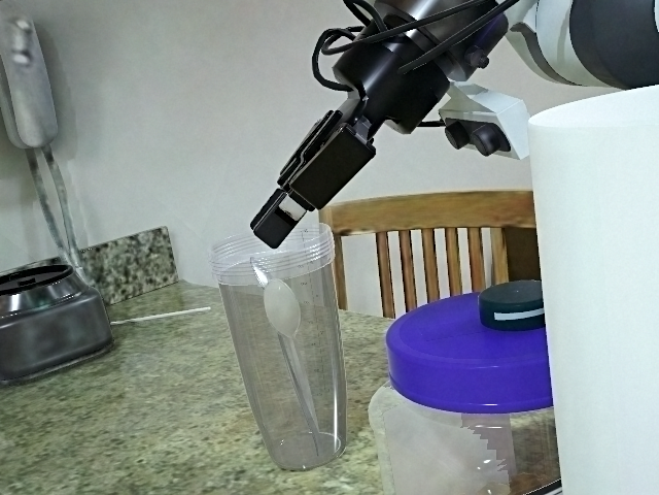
[request] Checking: how far is the tall clear plastic container @ x=295, y=307 from my camera right now in centimetres? No need to be exact.
[reply] 57 centimetres
[request] How far off is the surface at x=585, y=52 from whoever took this picture in centimetres? No need to be exact.
[reply] 48 centimetres
[request] Which one is less deep in the scene, the wooden chair @ x=407, y=211 or the surface at x=475, y=361?
[reply] the surface at x=475, y=361
[request] Compare the surface at x=130, y=299 with the surface at x=492, y=40: which one is closer to the camera?
[reply] the surface at x=492, y=40
[request] What is the depth value of the surface at x=117, y=383 in centimetres? No need to be exact.
[reply] 89 centimetres
[request] Now find how far the wooden chair @ x=407, y=211 is from the tall clear plastic container @ x=295, y=307. Measure in centimetres. No need to be exact.
[reply] 84 centimetres
[request] Estimate how far from the lens the surface at x=29, y=373 is. Measure in centimetres. No need to be exact.
[reply] 94 centimetres
